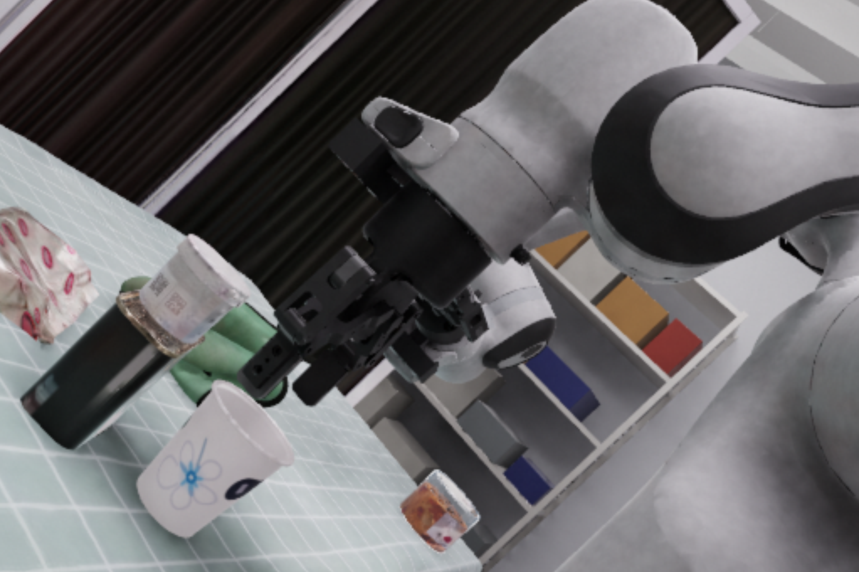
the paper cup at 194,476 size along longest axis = 10.1 cm
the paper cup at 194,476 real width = 5.8 cm
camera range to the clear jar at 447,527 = 101.9 cm
